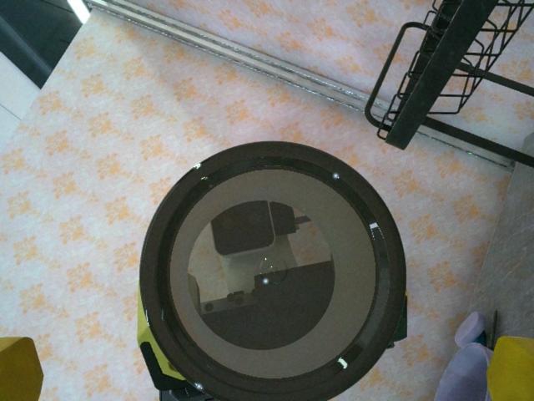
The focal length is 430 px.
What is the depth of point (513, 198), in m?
0.715
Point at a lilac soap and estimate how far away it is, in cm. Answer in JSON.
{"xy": [471, 324], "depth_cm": 61.0}
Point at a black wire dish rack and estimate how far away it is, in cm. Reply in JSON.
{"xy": [456, 32], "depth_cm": 27.4}
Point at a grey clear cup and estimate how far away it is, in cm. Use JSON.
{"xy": [266, 257], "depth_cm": 10.0}
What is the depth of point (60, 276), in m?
0.821
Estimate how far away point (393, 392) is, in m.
0.754
